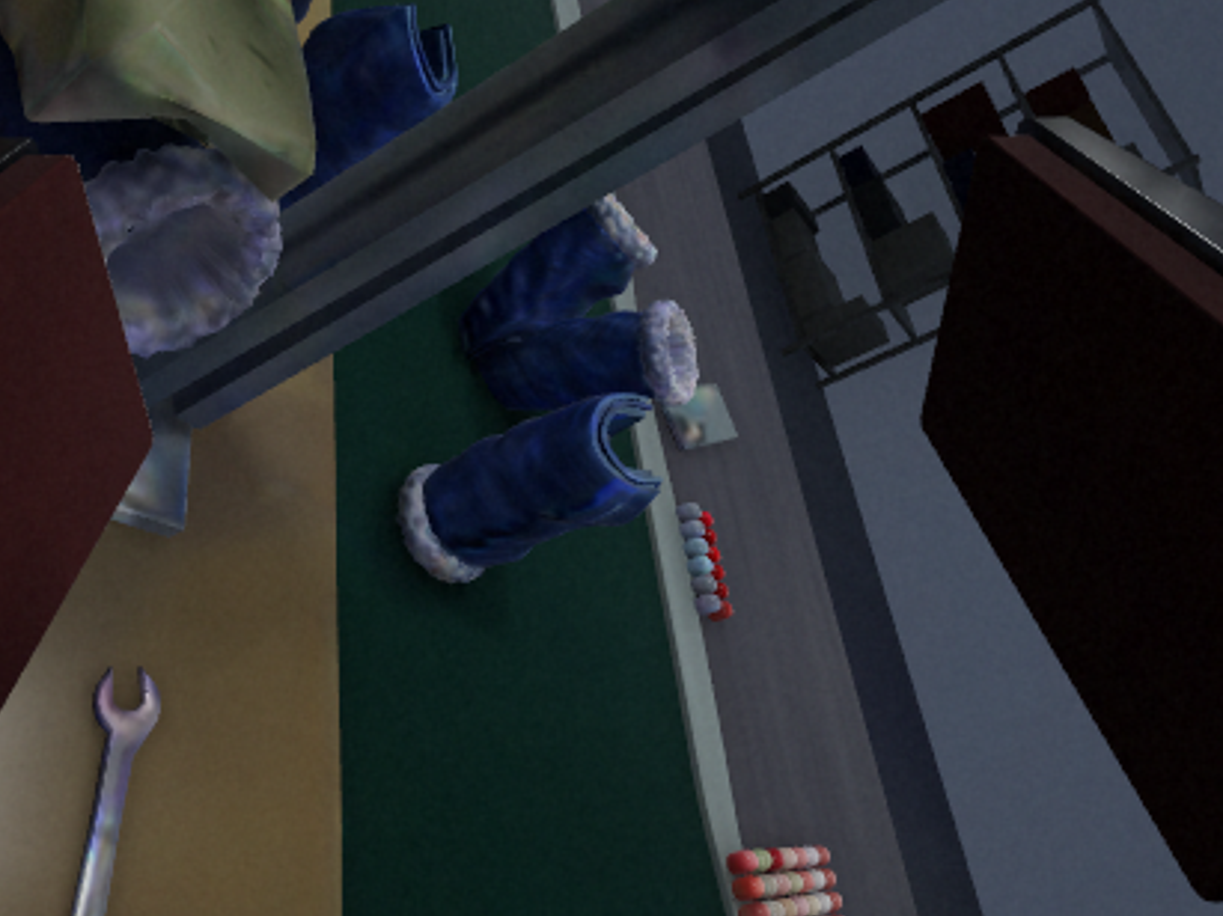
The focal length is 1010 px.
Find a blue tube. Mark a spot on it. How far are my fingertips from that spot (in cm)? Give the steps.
Where the fingertips would meet: pixel (535, 298), depth ≈ 7.4 cm
Blue tube: pixel (554, 450), depth ≈ 54.4 cm
Forward = object depth - fingertip depth = 54.4 - 7.4 = 47.0 cm
Right of the fingertips ≈ -0.2 cm
Down from the fingertips ≈ 2.0 cm
Distance = sqrt(forward^2 + right^2 + down^2) = sqrt(47.0^2 + (-0.2)^2 + 2.0^2) = 47.0 cm
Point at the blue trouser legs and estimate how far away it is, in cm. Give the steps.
Pixel: (498, 316)
Edge pixels: (461, 336), (636, 229)
Size in pixels = sqrt((636 - 461)^2 + (336 - 229)^2) = 205 px
Actual size ≈ 14.4 cm
Distance = focal length * actual size / size in pixels = 1010 * 14.4 / 205 = 70.9 cm
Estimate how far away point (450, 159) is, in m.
0.367
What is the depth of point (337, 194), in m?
0.399
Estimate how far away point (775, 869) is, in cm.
76.3
